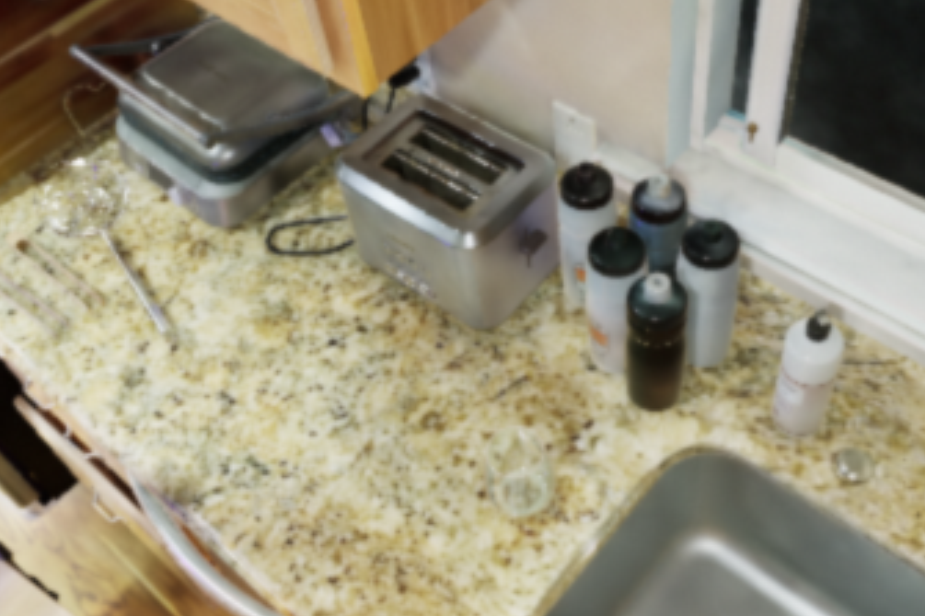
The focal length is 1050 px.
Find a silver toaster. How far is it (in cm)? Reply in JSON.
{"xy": [437, 167], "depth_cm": 134.9}
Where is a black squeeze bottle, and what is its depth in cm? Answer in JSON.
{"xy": [661, 310], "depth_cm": 115.5}
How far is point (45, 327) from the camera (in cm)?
146.2
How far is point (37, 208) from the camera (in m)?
1.639
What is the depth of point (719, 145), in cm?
127.9
